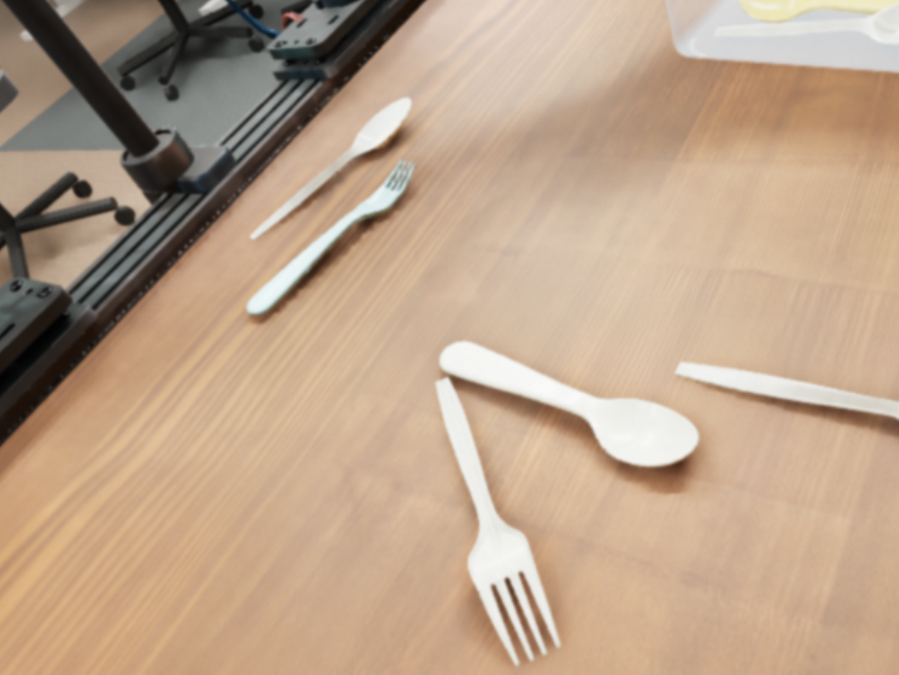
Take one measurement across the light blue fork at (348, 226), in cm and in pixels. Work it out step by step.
Actual size ≈ 15.6 cm
Opposite edges: (254, 314), (415, 166)
Size in the image = √((415 - 254)² + (314 - 166)²) = 219 px
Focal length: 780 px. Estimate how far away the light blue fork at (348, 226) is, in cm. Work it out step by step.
Depth = focal length · actual size / size in the image = 780 · 15.6 / 219 = 55.6 cm
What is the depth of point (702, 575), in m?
0.310
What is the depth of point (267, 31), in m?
0.765
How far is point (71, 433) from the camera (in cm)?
49.7
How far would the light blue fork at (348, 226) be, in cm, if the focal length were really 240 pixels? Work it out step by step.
Depth = focal length · actual size / size in the image = 240 · 15.6 / 219 = 17.1 cm
